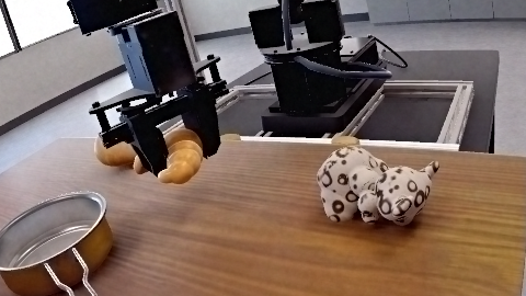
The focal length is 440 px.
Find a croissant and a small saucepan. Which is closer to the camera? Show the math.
Croissant: pixel (183, 150), depth ≈ 29.2 cm
Small saucepan: pixel (50, 258), depth ≈ 25.5 cm
Comparison: 25.5 < 29.2
Closer: small saucepan
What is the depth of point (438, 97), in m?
0.535
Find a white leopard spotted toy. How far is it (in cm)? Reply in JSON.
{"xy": [397, 200], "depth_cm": 21.7}
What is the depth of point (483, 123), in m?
0.440
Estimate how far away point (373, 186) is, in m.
0.238
